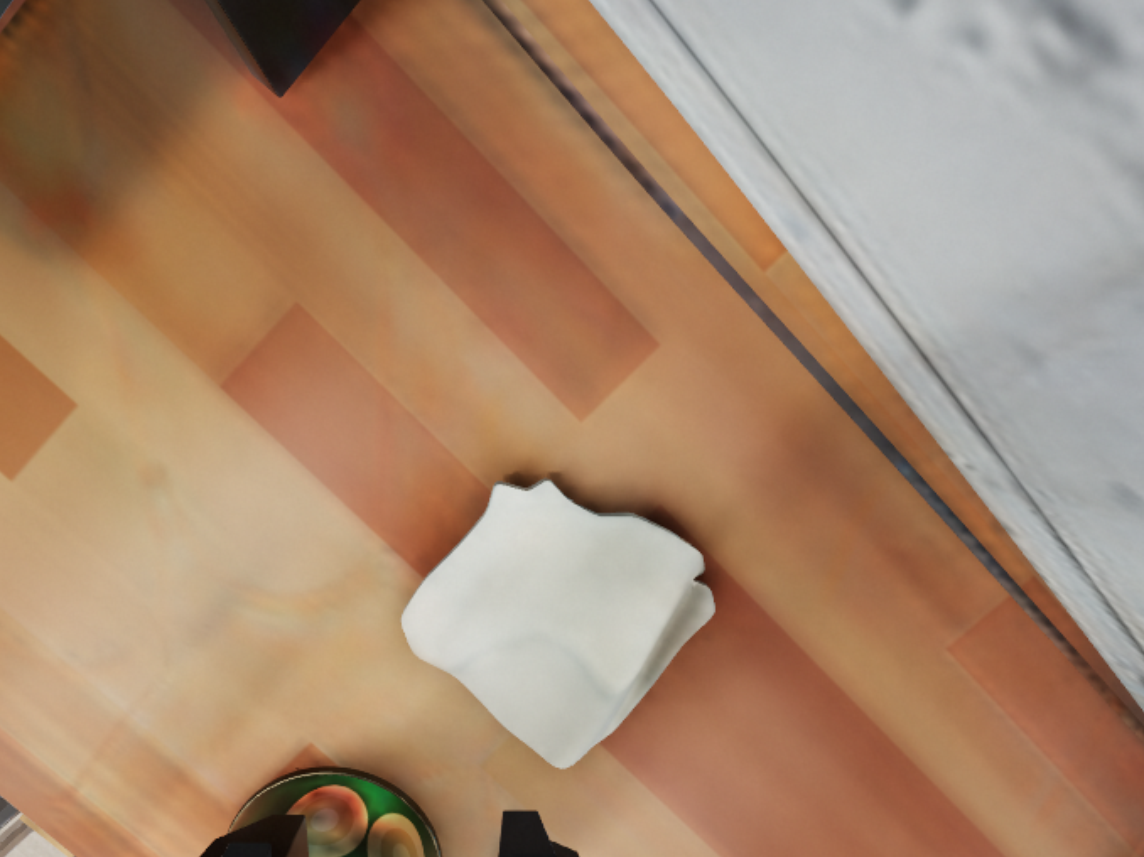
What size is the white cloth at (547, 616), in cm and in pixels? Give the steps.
Real size: about 6.7 cm
Edge pixels: (479, 701), (633, 513)
Apparent size = sqrt((633 - 479)^2 + (701 - 513)^2) = 243 px
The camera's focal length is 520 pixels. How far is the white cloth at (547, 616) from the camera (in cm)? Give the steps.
Distance from the camera = focal length * real size / apparent size = 520 * 6.7 / 243 = 14.3 cm
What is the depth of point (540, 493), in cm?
13.1
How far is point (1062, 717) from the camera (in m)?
0.147
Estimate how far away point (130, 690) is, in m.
0.147
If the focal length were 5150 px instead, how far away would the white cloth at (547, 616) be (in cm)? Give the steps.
Distance from the camera = focal length * real size / apparent size = 5150 * 6.7 / 243 = 142.0 cm
